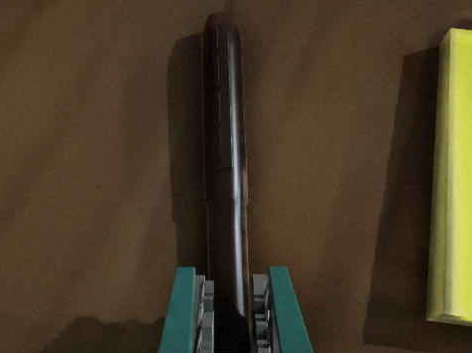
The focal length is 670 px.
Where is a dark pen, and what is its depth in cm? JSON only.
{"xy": [218, 96], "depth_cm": 16.6}
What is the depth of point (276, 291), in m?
0.133
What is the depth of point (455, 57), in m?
0.170
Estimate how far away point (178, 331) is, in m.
0.121
